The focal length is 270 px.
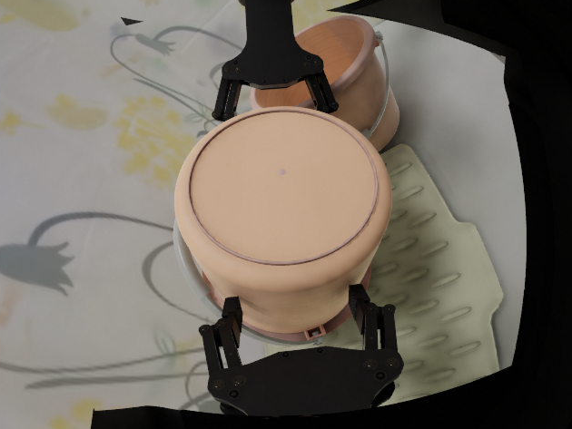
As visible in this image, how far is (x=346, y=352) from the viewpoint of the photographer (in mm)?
114

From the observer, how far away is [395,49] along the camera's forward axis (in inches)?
16.89

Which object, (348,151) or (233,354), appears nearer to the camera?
(233,354)

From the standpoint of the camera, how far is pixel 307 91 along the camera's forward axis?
0.424 m

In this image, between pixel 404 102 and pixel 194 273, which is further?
pixel 404 102

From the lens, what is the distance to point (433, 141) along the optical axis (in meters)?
0.326

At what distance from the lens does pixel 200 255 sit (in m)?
0.147

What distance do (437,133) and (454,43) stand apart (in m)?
0.213

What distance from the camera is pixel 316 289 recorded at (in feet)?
0.477

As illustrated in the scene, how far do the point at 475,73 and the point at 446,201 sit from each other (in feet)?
0.753

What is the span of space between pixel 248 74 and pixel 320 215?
0.475ft

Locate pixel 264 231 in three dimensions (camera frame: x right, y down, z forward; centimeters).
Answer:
(-1.2, 1.0, 15.0)

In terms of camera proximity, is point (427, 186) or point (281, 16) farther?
point (427, 186)

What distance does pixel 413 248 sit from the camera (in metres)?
0.295

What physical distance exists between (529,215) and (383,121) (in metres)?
0.354

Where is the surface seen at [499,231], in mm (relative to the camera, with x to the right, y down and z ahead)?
(240, 19, 235)

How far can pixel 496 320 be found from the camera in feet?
0.677
